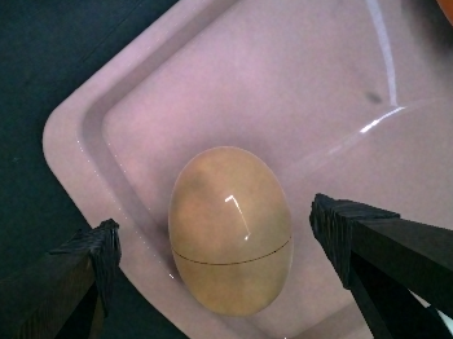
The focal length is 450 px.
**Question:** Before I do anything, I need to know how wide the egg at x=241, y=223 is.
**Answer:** 3.9 centimetres.

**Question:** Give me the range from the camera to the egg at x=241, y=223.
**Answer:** 13.4 centimetres.

